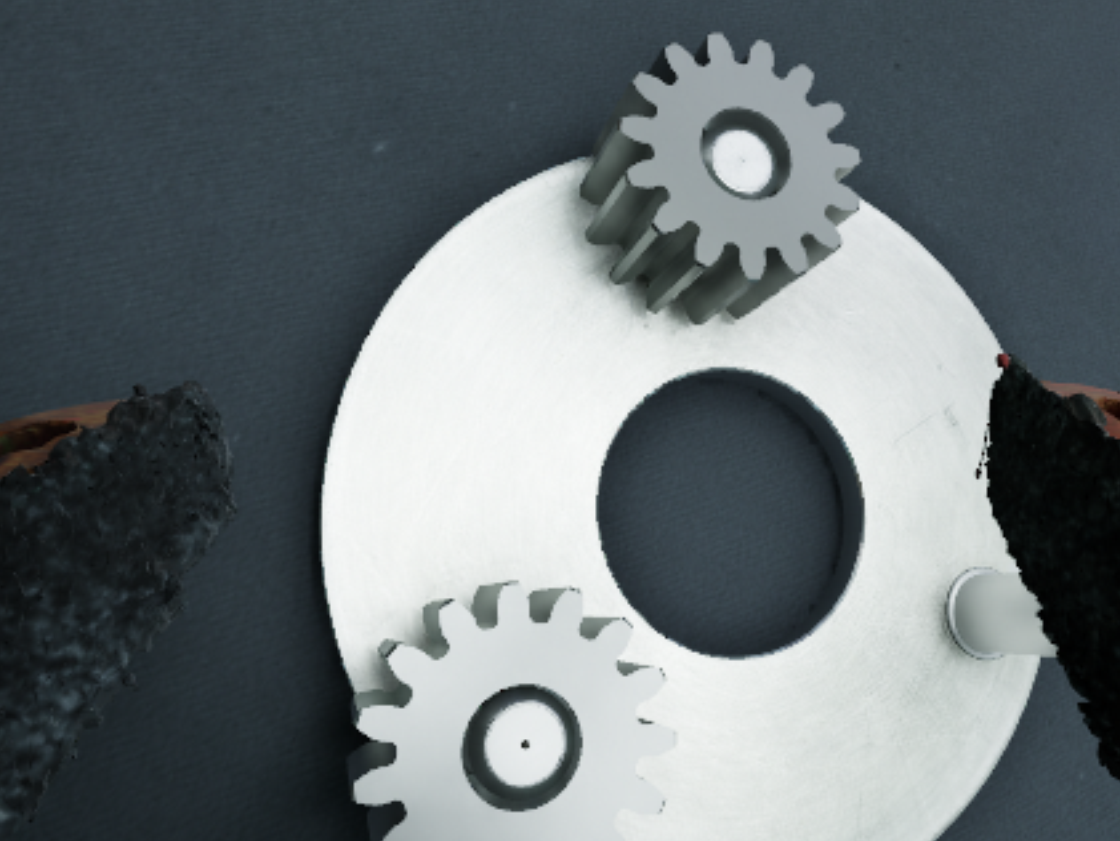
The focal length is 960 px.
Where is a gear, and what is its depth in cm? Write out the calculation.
Pixel: (677, 97)
Edge pixels: (609, 278), (805, 98)
Apparent span = sqrt((805 - 609)^2 + (278 - 98)^2) = 266 px
Physical span: about 4.4 cm
Depth = focal length * physical span / apparent span = 960 * 4.4 / 266 = 15.9 cm
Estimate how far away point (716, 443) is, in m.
0.18
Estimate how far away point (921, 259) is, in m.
0.19
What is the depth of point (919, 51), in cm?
21.4
